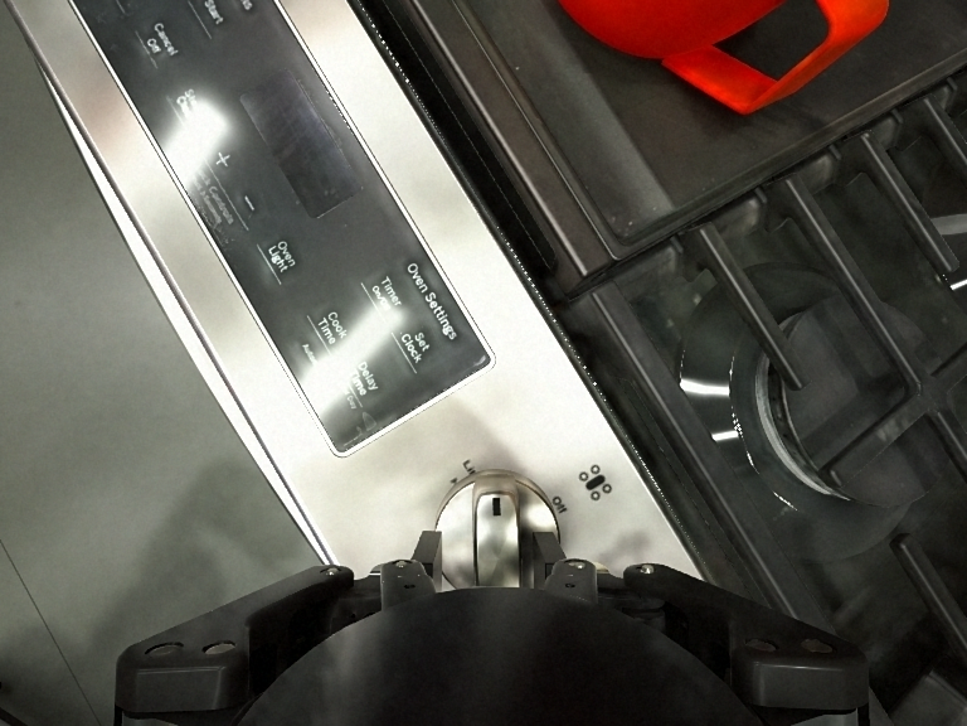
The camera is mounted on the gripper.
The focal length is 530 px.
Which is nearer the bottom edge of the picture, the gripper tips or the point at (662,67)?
The gripper tips are closer to the bottom edge than the point at (662,67).
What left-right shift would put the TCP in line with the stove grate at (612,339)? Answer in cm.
5.1 cm to the right, roughly.
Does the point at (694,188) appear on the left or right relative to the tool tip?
I'd say right.
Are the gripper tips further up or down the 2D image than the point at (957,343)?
The gripper tips are further down in the 2D image.
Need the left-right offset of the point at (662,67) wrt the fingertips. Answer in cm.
My estimate is 8.4 cm to the right.
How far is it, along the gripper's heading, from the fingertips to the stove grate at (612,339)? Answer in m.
That'd be 0.019 m.
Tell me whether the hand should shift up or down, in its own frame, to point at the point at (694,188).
You'd move up.
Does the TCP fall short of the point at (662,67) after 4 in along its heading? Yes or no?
no
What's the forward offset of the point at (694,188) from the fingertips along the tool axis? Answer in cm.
Approximately 4.2 cm.
